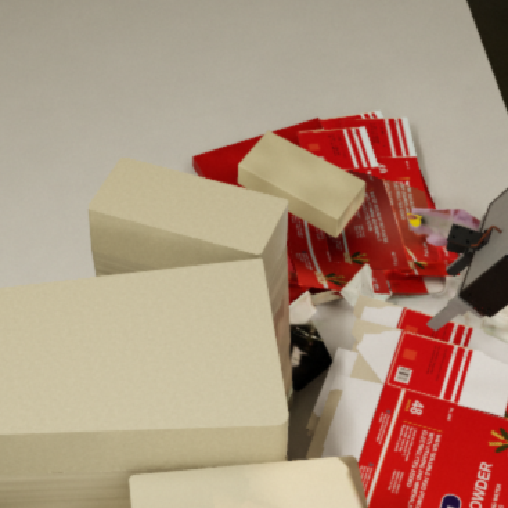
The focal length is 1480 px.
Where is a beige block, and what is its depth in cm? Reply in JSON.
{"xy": [276, 158], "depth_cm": 201.0}
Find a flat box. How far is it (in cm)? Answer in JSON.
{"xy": [456, 337], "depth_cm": 182.5}
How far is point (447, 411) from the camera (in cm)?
173.7
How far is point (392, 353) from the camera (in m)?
1.794
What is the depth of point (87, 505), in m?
1.450
